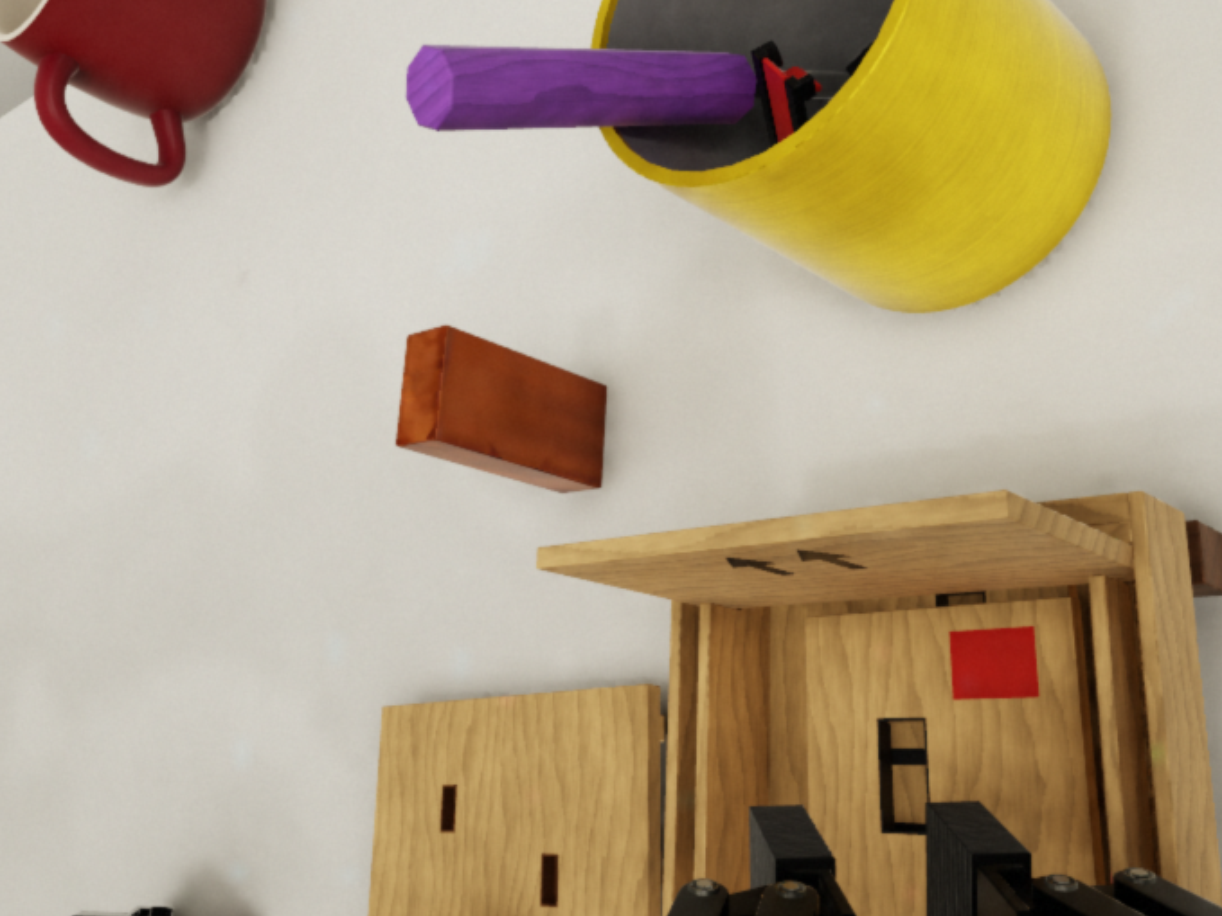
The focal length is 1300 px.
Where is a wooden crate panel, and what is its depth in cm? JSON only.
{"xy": [911, 547], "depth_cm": 19.9}
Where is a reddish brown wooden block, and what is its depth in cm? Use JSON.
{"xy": [440, 414], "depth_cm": 30.4}
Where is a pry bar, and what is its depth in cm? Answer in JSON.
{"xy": [704, 94], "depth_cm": 25.9}
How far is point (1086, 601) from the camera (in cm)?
23.0
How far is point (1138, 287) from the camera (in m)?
0.259
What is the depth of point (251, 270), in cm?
50.1
